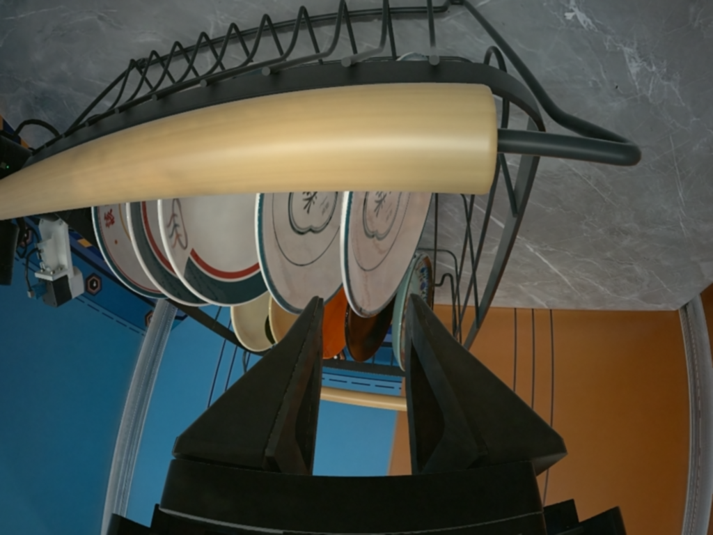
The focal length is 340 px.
How far are the fingers' ends from the white plate at [382, 267]?

133 mm

How far off is the spot at [99, 3] from the hand's fingertips?

336 mm

I need to know whether the spot at [585, 175] is less than 120 mm from the hand's fingertips.

nope

